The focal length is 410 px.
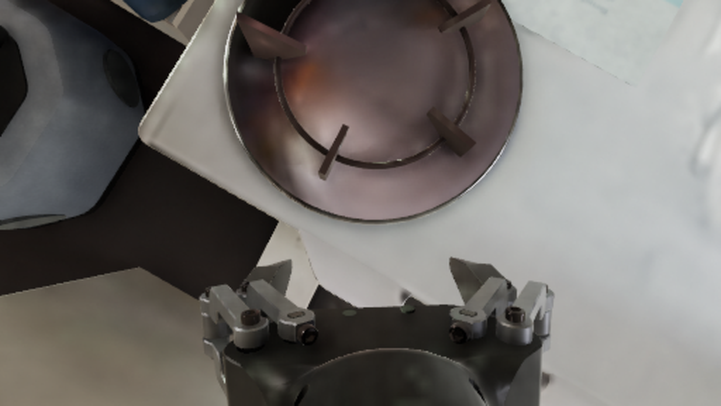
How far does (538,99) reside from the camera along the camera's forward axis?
0.32m

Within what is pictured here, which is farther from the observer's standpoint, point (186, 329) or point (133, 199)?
point (133, 199)

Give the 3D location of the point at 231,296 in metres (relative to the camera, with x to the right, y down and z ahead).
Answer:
(-0.043, 0.031, 0.138)

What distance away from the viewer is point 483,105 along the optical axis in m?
0.31

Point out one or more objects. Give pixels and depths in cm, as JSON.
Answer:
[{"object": "stove grate", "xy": [269, 50], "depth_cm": 28.5}]

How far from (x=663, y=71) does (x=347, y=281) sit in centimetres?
30.2

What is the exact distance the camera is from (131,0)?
15.29 inches

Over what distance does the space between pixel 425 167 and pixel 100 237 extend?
1.10 meters

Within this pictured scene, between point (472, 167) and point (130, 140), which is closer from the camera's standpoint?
point (472, 167)

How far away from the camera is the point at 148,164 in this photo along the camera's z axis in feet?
3.67

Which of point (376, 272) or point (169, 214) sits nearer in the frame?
point (376, 272)

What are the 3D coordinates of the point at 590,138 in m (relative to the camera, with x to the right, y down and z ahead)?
(0.181, -0.050, 0.322)

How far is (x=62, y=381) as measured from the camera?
1.763ft

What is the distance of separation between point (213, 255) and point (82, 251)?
1.136ft

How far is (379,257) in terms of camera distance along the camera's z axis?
31.2 cm

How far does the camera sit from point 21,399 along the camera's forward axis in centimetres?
47.3

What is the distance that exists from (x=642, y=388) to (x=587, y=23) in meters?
0.29

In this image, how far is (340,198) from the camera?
30.2 centimetres
